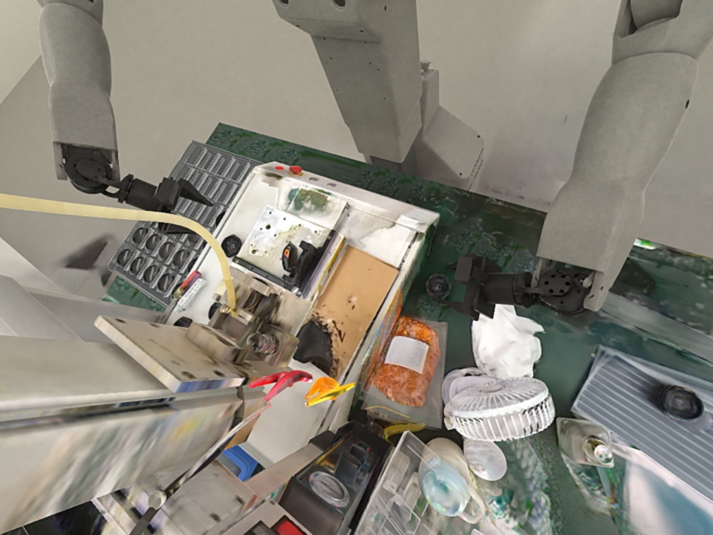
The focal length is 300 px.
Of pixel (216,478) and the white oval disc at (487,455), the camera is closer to pixel (216,478).
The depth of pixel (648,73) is 15 in.
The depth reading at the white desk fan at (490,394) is 18 in.
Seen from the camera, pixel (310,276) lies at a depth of 22 in.
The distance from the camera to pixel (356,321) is 22 in.
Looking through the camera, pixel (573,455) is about 19 in away.
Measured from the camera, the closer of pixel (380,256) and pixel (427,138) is pixel (380,256).
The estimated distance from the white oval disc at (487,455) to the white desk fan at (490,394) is 5 in.
